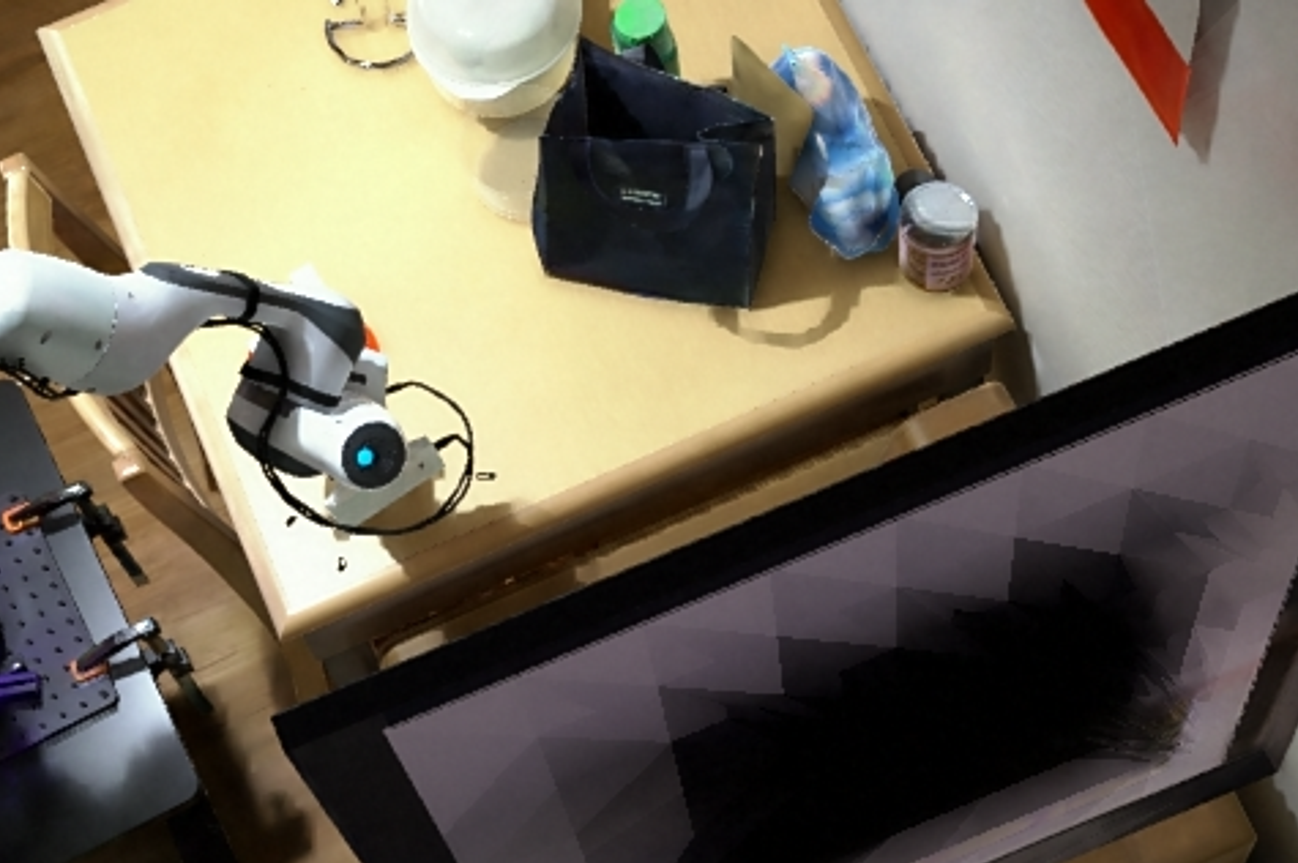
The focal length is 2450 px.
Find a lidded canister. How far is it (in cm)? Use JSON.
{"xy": [949, 258], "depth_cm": 273.0}
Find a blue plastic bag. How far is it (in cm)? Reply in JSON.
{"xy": [845, 214], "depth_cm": 274.8}
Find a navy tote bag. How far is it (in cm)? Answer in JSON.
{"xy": [632, 206], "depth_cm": 271.2}
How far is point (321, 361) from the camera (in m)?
2.406
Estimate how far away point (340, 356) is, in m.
2.417
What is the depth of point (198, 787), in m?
2.702
